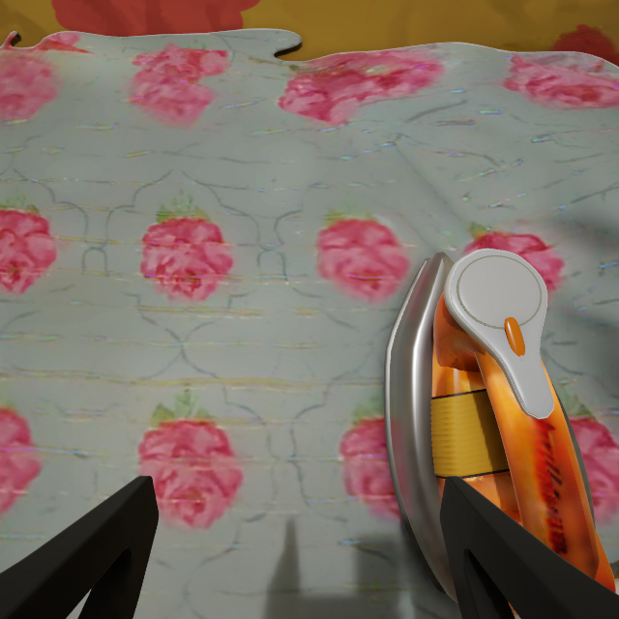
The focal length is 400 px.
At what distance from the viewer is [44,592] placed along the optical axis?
0.192 feet

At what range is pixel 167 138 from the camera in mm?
367

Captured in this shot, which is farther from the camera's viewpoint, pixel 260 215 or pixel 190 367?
pixel 260 215

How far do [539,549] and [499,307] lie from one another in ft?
0.53

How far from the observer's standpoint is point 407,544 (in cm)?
28.2

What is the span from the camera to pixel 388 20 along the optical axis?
407mm

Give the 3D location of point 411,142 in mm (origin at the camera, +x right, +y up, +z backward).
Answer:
(89, 146, -354)

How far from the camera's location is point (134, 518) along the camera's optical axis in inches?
3.41

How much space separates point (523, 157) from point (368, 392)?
23.3 cm

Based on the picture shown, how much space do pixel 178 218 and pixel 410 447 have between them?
25.8cm

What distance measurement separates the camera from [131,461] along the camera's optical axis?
294 mm

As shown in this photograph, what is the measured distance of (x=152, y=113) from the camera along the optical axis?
37.4 cm

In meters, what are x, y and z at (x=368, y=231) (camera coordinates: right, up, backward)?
(0.050, 0.066, -0.344)

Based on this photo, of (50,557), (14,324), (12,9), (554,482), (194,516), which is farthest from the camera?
(12,9)

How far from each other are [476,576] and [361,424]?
0.22 m

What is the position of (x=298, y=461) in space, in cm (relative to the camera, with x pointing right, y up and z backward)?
(-0.8, -11.1, -29.5)

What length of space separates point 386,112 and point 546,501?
1.041ft

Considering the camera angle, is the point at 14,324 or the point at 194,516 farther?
the point at 14,324

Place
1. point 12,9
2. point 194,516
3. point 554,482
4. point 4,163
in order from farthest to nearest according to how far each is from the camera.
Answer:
point 12,9, point 4,163, point 194,516, point 554,482

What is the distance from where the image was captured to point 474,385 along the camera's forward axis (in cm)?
24.4

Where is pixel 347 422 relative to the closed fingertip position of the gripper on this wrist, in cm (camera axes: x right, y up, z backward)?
(3.1, -3.9, -20.3)

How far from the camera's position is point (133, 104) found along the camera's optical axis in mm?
377

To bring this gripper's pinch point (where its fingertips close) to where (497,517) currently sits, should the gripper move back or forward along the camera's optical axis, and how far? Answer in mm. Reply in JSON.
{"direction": "back", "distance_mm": 23}

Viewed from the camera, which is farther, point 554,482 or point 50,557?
point 554,482

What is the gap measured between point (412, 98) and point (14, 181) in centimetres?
35.6

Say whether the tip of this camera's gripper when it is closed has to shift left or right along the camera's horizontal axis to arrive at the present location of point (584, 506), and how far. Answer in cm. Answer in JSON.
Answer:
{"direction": "right", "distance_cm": 12.9}

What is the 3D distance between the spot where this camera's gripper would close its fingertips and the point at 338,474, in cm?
20.9
